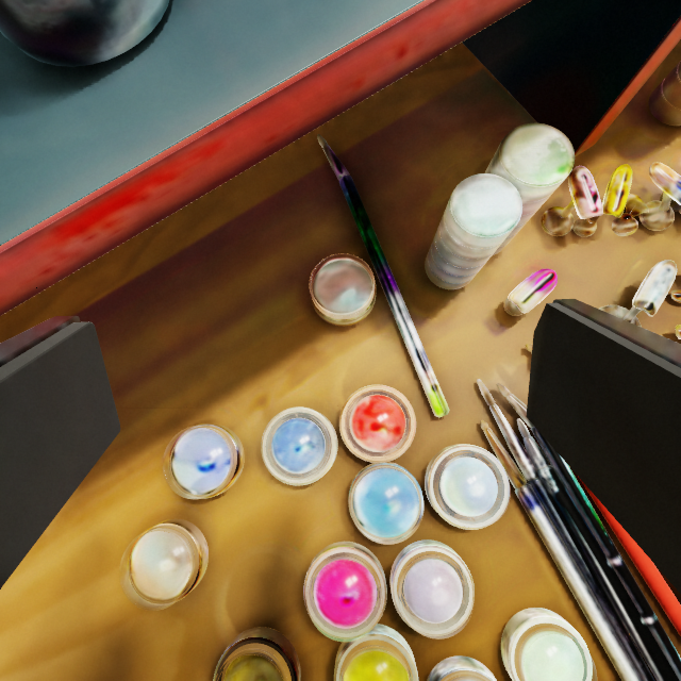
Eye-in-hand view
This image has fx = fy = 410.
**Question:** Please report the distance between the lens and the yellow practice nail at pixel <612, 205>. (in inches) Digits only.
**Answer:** 8.5

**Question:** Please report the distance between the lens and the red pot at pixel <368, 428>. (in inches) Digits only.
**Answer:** 7.9

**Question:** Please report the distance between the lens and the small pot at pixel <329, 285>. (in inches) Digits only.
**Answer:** 8.6

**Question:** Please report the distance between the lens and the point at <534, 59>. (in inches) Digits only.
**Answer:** 9.1

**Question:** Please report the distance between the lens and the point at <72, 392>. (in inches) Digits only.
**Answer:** 2.5

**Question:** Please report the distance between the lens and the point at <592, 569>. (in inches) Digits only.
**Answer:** 7.6

